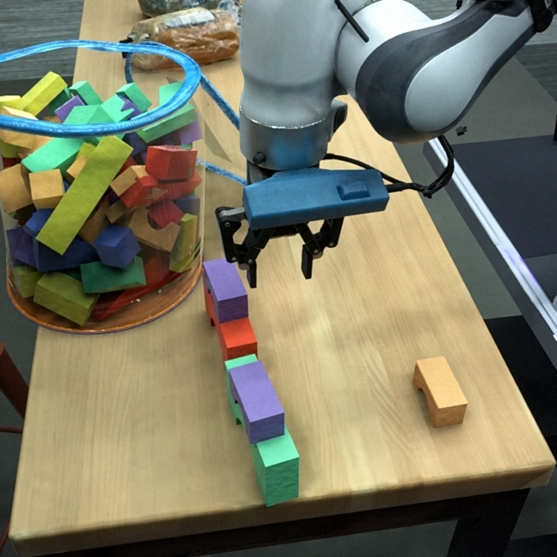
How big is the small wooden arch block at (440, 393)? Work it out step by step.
True span ≈ 8.4 cm
Edge pixels: (425, 359), (455, 424)
Span in pixels = √((455 − 425)² + (424 − 359)²) = 72 px
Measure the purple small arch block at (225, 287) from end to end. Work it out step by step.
True span ≈ 8.3 cm
Edge pixels: (215, 259), (237, 319)
Span in pixels = √((237 − 215)² + (319 − 259)²) = 64 px
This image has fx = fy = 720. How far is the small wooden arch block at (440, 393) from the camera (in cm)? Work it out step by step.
Distance from the camera = focal length × true span / span in pixels = 720 × 8.4 / 72 = 84.0 cm
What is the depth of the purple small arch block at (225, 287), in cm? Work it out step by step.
Distance from the camera = focal length × true span / span in pixels = 720 × 8.3 / 64 = 93.4 cm
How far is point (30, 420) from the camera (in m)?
0.853
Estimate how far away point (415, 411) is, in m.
0.861
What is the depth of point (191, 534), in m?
0.785
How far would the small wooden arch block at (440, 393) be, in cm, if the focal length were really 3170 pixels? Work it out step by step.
Distance from the camera = focal length × true span / span in pixels = 3170 × 8.4 / 72 = 369.8 cm
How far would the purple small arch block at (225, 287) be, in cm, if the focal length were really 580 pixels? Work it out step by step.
Distance from the camera = focal length × true span / span in pixels = 580 × 8.3 / 64 = 75.2 cm
